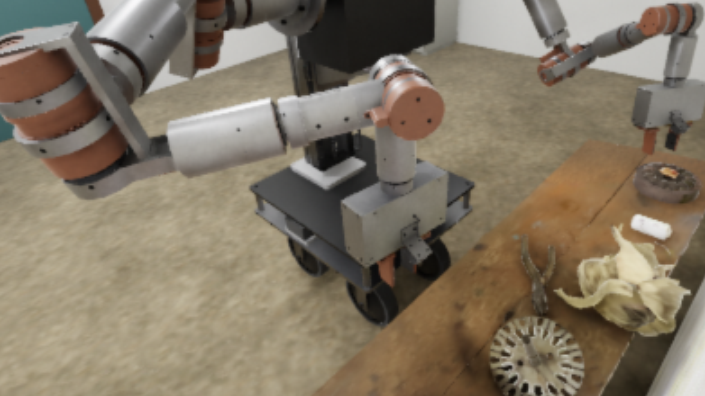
Say which is nearer to the lens: the olive brown handled pliers at (540, 283) or the large slotted grey disc at (532, 368).
Answer:
the large slotted grey disc
Say which is nearer to the lens: the spot at pixel (305, 375) or the spot at pixel (671, 13).
Answer:
the spot at pixel (671, 13)
Say which is nearer to the lens: the spot at pixel (204, 333) or the spot at pixel (586, 162).
Answer:
the spot at pixel (586, 162)
Say which is nearer to the lens: the spot at pixel (26, 297) or the spot at pixel (15, 243).
Answer:
the spot at pixel (26, 297)
